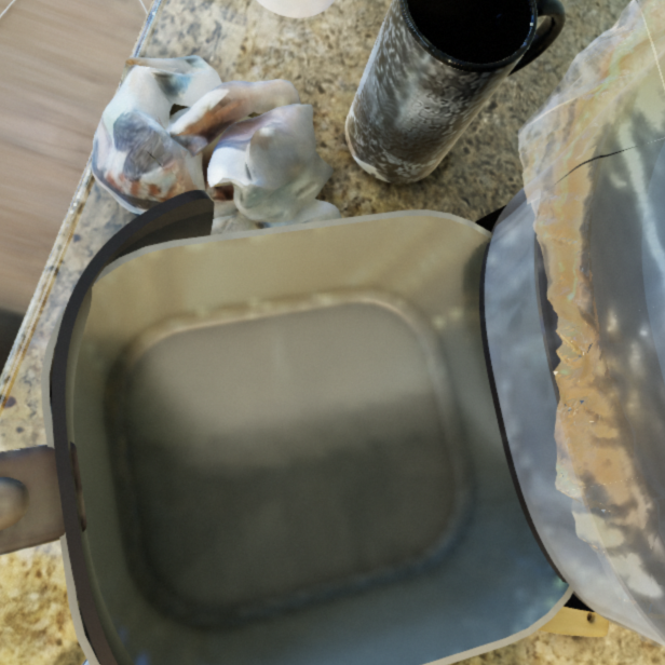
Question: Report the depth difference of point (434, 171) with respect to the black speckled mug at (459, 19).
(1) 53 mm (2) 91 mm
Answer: (2) 91 mm

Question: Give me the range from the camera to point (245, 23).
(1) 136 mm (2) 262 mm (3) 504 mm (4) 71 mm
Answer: (3) 504 mm

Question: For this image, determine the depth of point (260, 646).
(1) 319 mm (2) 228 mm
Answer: (1) 319 mm

